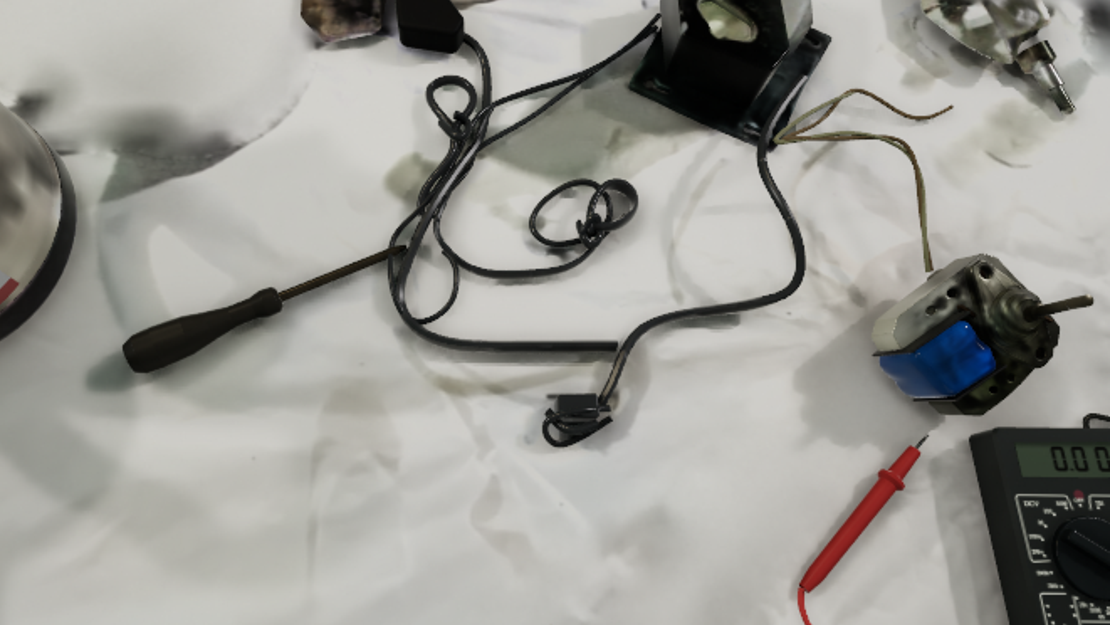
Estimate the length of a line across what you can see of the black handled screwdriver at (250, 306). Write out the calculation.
Actual size: about 15.8 cm
Edge pixels: (126, 360), (395, 245)
Size in pixels = sqrt((395 - 126)^2 + (360 - 245)^2) = 293 px
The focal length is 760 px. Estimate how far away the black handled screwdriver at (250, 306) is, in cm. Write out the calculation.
Depth = focal length * actual size / size in pixels = 760 * 15.8 / 293 = 41.0 cm
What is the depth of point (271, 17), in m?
0.51
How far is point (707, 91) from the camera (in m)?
0.48
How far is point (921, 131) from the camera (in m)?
0.47
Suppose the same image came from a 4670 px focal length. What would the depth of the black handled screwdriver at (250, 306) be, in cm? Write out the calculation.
Depth = focal length * actual size / size in pixels = 4670 * 15.8 / 293 = 251.8 cm
